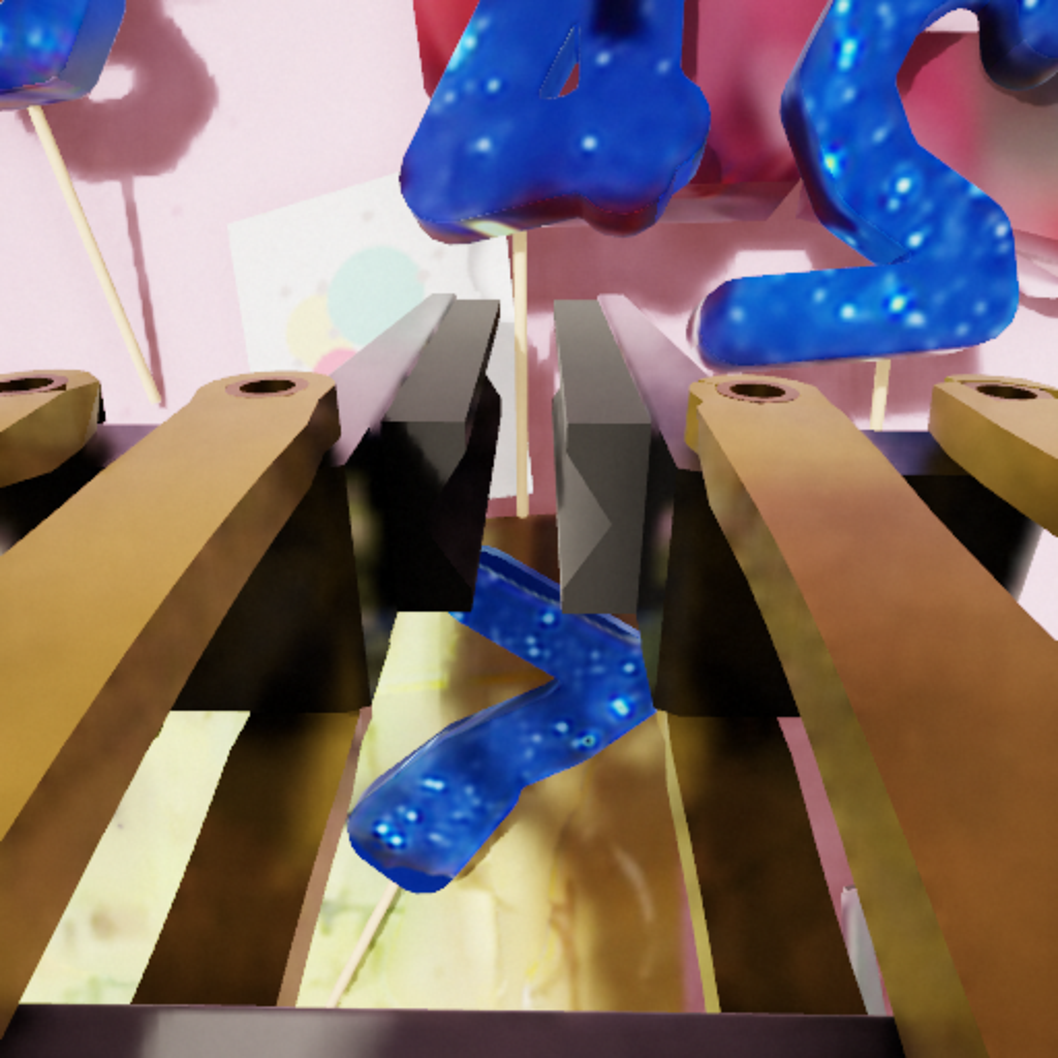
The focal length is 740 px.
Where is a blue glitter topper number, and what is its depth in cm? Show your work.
Position in the image: (916, 308)
Edges: (789, 146), (1014, 239)
Span in pixels = sqrt((1014 - 789)**2 + (239 - 146)**2) = 243 px
Actual span ~ 3.5 cm
Distance = focal length * actual span / span in pixels = 740 * 3.5 / 243 = 10.7 cm
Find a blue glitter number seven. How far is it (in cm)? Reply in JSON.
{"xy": [527, 744], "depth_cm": 13.2}
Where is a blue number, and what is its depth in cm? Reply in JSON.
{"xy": [58, 48], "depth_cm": 11.1}
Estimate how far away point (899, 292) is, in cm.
10.6
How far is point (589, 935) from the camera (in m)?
0.144
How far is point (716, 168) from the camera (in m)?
0.115
